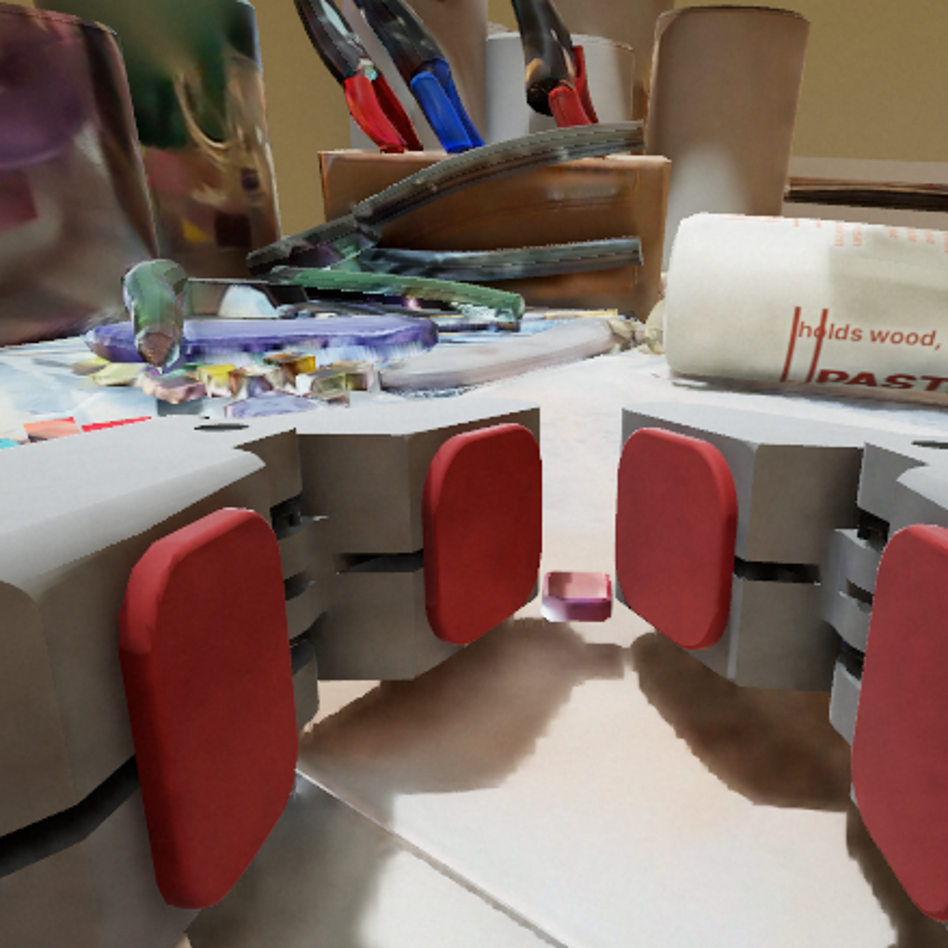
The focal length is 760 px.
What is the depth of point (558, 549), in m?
0.180
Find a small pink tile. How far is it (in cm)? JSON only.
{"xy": [564, 597], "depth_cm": 13.2}
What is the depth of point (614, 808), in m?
0.110
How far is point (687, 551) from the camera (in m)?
0.108
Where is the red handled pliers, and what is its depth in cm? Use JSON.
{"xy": [556, 70], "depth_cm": 38.7}
